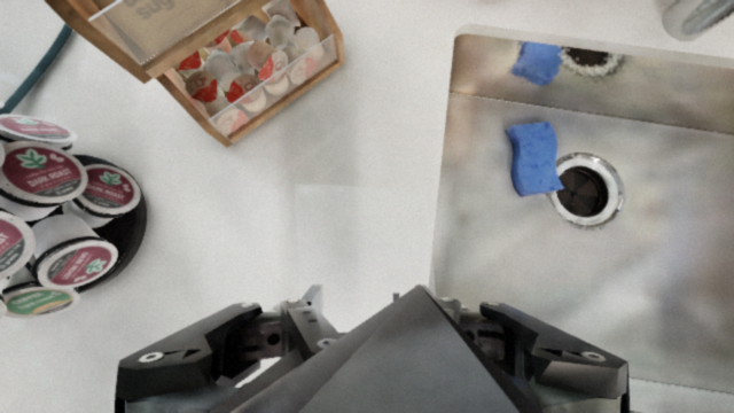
| left or right from the gripper to the coffee pod @ (x=39, y=178) | left |
| distance from fingertips to the creamer cup @ (x=272, y=64) | 24.4 centimeters |
| gripper lateral delta to the blue sponge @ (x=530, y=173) | 25.9 centimeters right |
| forward gap from the gripper tips along the tool axis to the coffee pod @ (x=39, y=178) | 2.9 centimeters |
| the blue sponge distance along gripper axis | 30.6 centimeters |
